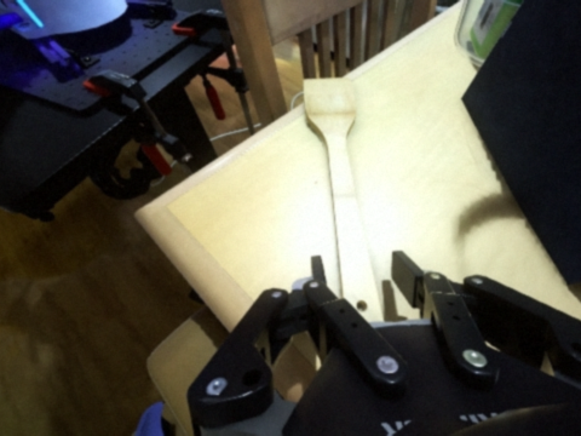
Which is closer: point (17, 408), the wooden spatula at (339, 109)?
wooden spatula at (339, 109)

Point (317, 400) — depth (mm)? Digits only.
65

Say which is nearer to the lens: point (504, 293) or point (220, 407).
point (220, 407)

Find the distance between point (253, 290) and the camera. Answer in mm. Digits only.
186

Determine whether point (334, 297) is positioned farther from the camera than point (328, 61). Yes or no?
No

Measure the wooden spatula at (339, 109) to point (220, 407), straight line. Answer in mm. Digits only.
278

